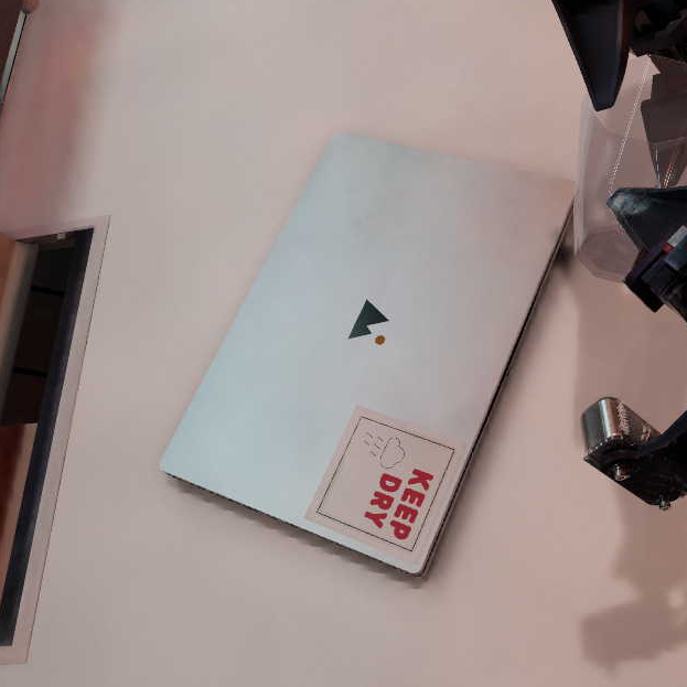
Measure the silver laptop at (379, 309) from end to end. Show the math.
Physical span ≈ 32.0 cm
Edge pixels: (290, 525), (444, 154)
Span in pixels = √((444 - 290)² + (525 - 154)²) = 402 px
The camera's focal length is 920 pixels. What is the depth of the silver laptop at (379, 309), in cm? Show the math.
Distance = focal length · physical span / span in pixels = 920 · 32.0 / 402 = 73.2 cm
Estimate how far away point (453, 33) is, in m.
0.85
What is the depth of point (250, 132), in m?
0.86
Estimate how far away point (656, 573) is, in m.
0.60
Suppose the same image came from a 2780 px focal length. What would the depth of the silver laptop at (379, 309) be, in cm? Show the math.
Distance = focal length · physical span / span in pixels = 2780 · 32.0 / 402 = 221.3 cm
